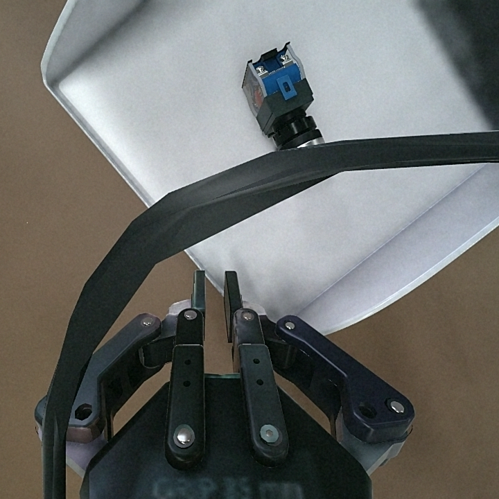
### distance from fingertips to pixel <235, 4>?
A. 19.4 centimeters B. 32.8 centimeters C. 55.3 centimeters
A

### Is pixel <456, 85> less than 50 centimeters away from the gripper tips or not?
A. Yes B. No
A

